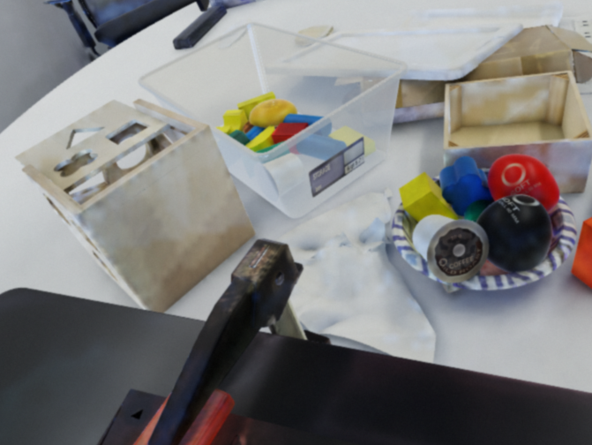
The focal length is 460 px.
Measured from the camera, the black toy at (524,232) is 33 cm away.
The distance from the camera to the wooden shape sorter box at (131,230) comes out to 41 cm.
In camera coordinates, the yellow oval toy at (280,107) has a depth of 64 cm.
